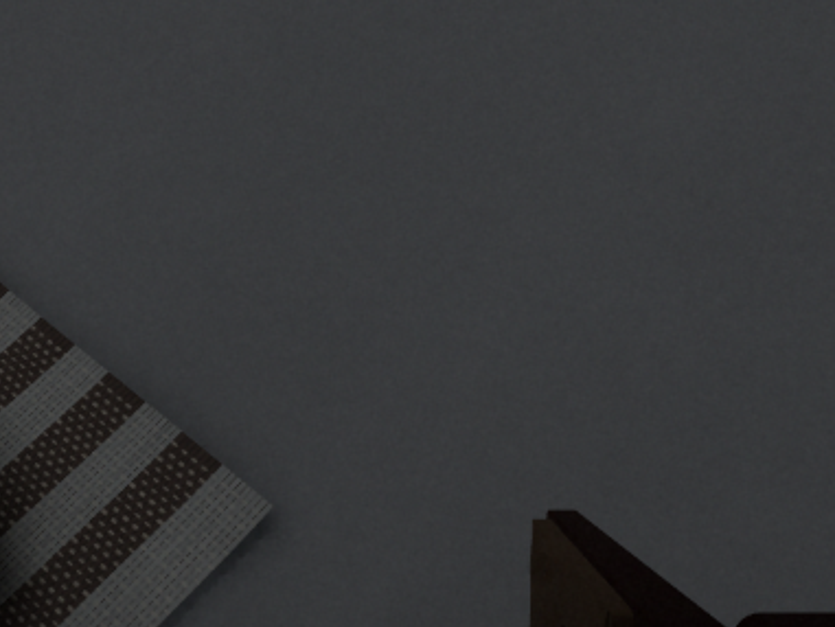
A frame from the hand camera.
Q: Is the target, the point at column 632, row 246, left or right of where the fingers are? Reply in plain English.
A: Relative to the gripper, the point at column 632, row 246 is on the right.
Q: Measure how far the point at column 432, row 185 is from the gripper's fingertips. Reply in plain English.
A: The gap from the gripper tips to the point at column 432, row 185 is around 0.165 m.
Q: How far is the point at column 632, row 246 beyond where the jaws currently end, along the gripper axis? Reply in plain English.
A: To be level with the point at column 632, row 246, the gripper must still advance 0.132 m.
Q: Which direction, up or down in its own view, must the hand go to point right at the point at column 632, row 246? Reply in plain English.
A: Pointing the TCP at the point at column 632, row 246 means moving it in the image up.
